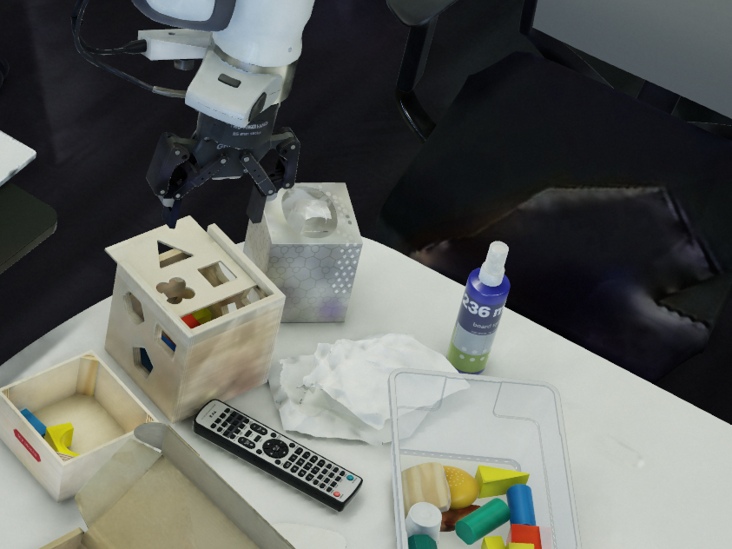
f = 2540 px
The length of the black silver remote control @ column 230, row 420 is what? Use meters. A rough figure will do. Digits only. 0.2
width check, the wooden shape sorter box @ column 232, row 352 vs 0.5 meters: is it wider no
